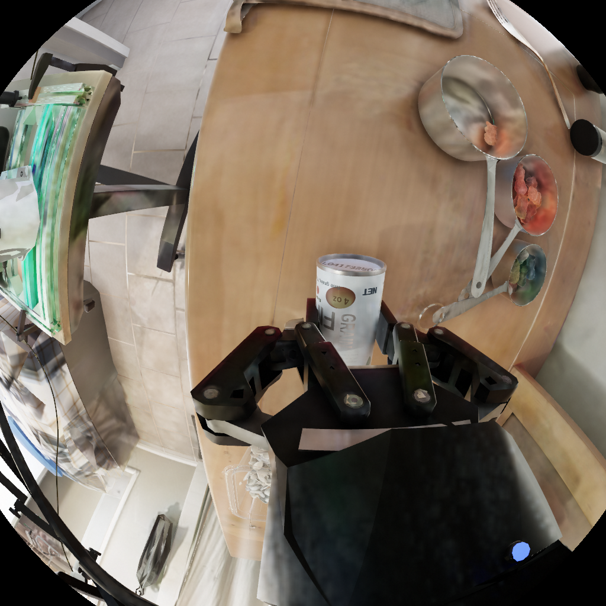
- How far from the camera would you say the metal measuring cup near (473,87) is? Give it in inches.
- Approximately 4.9 inches.
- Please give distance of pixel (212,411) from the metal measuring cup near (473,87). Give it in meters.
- Approximately 0.291 meters.
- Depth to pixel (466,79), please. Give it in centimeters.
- Approximately 12.0 centimeters.
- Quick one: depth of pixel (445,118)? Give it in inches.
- Approximately 4.6 inches.
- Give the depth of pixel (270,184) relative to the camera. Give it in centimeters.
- Approximately 17.4 centimeters.
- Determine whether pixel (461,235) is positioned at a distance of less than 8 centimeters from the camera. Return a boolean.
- False
